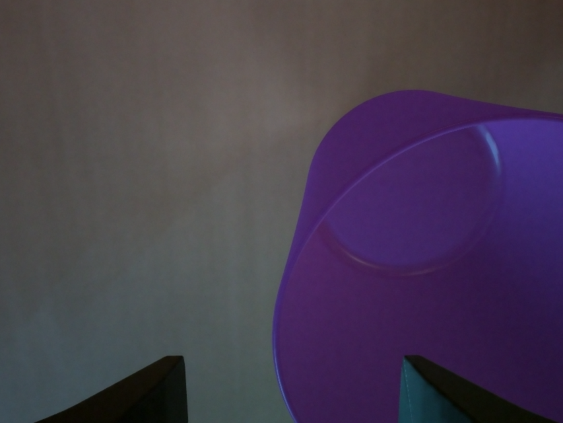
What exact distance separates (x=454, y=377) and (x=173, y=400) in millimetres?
38

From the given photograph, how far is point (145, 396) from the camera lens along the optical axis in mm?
81

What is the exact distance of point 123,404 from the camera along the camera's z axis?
0.251ft

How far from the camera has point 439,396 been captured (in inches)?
3.24

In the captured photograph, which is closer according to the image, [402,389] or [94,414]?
[94,414]

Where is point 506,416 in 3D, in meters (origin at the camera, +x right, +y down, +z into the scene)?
(0.023, 0.021, 0.071)

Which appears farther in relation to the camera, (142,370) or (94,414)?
(142,370)

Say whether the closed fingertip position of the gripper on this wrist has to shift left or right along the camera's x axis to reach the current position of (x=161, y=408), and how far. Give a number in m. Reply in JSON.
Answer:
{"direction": "left", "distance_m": 0.017}

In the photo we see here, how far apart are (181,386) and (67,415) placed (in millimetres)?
33

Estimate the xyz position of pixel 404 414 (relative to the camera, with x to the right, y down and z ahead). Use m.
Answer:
(0.018, 0.030, 0.105)

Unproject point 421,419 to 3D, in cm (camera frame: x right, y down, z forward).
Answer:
(1.8, 2.7, 9.2)

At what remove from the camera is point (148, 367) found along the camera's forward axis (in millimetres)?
96

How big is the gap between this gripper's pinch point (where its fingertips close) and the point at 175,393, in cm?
2.0

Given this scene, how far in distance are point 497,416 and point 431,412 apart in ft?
0.05

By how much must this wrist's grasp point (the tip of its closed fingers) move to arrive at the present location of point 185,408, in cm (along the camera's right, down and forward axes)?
(-1.6, 0.2, -0.2)

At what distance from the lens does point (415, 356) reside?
10.4 cm

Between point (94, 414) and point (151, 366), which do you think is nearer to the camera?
point (94, 414)

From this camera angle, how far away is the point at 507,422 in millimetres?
69

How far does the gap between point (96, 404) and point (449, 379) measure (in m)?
0.04

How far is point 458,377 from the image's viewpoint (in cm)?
8.9

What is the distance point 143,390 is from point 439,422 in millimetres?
35

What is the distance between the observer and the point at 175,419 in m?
0.10

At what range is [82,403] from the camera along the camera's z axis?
3.04 inches
